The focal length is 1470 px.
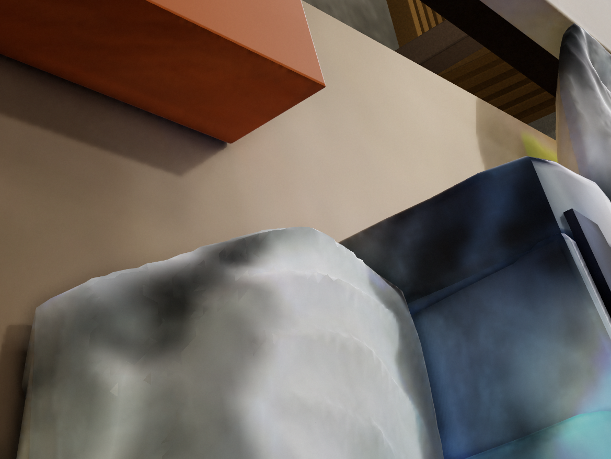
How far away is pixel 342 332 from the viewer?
0.27m

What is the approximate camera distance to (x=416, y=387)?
0.942 ft

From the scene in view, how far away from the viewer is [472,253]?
0.30 metres

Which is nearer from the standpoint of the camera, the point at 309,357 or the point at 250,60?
the point at 309,357

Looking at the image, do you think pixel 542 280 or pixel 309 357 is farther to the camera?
pixel 542 280

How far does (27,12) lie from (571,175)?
0.385ft

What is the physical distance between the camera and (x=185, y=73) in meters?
0.32

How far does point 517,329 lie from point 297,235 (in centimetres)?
5.0

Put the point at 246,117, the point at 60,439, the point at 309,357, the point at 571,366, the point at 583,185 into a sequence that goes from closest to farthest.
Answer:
1. the point at 60,439
2. the point at 309,357
3. the point at 571,366
4. the point at 583,185
5. the point at 246,117

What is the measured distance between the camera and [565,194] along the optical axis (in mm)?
304

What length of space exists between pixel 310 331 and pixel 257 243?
23 millimetres

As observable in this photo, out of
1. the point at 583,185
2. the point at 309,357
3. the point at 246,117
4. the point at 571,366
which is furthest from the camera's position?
the point at 246,117

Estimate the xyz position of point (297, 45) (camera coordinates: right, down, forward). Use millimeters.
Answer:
(-2, -42, 334)

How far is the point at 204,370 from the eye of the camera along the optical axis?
0.25 meters

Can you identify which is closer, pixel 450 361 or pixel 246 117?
pixel 450 361

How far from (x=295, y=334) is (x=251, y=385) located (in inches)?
0.63

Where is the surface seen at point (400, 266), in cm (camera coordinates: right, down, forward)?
(2.0, 0.8, 31.0)

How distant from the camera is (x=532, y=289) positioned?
0.30 m

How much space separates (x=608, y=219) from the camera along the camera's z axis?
31.4cm

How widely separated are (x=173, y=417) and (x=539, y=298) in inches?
3.48

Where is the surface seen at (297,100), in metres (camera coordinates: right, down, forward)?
(-0.002, -0.030, 0.339)

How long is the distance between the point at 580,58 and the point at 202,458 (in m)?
0.30

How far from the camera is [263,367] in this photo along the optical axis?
256 millimetres
